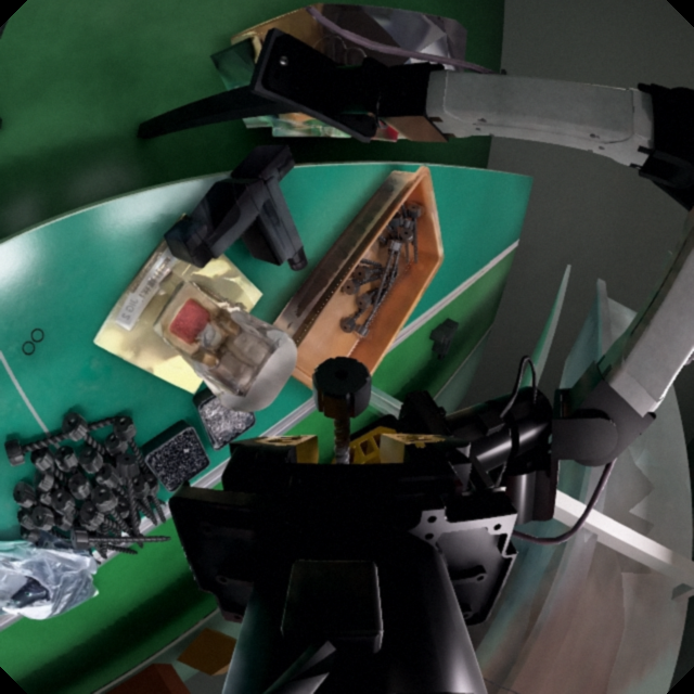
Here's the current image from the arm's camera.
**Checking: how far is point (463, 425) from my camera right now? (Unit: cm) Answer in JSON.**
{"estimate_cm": 22.7}

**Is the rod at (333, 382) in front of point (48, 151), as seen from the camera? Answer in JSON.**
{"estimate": true}

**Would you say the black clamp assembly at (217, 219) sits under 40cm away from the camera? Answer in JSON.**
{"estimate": true}

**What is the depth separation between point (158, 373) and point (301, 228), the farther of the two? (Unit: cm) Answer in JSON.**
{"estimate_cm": 8.8}

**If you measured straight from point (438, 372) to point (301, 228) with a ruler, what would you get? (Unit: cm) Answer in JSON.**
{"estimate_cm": 108.4}

